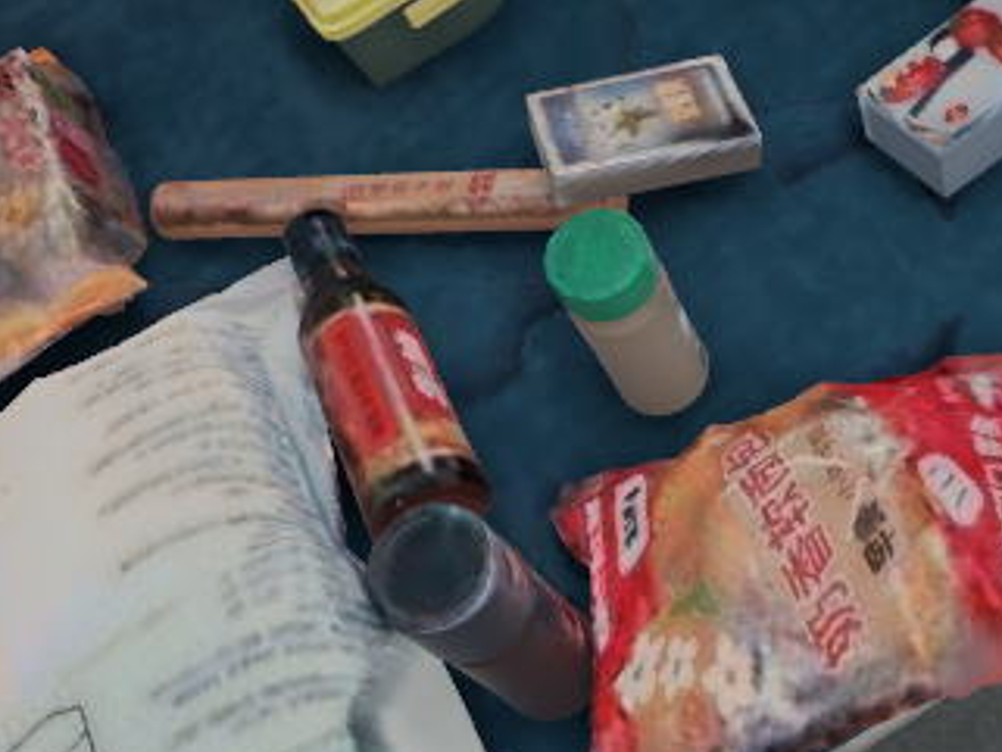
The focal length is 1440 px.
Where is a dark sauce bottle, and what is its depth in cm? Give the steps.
Pixel: (397, 444)
Endpoints: (325, 419), (439, 375)
Span in pixels = √((439 - 325)² + (419 - 375)²) = 122 px
Physical span ≈ 4.9 cm
Distance = focal length × physical span / span in pixels = 1440 × 4.9 / 122 = 57.8 cm
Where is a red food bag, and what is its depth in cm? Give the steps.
Pixel: (810, 560)
Endpoints: (753, 415), (879, 723)
Span in pixels = √((879 - 753)² + (723 - 415)²) = 333 px
Physical span ≈ 11.9 cm
Distance = focal length × physical span / span in pixels = 1440 × 11.9 / 333 = 51.5 cm
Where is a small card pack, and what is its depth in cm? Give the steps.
Pixel: (569, 132)
Endpoints: (537, 152), (747, 109)
Span in pixels = √((747 - 537)² + (152 - 109)²) = 214 px
Physical span ≈ 9.1 cm
Distance = focal length × physical span / span in pixels = 1440 × 9.1 / 214 = 61.2 cm
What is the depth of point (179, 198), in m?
0.67
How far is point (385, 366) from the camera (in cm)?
57.6
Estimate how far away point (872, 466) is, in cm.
50.8
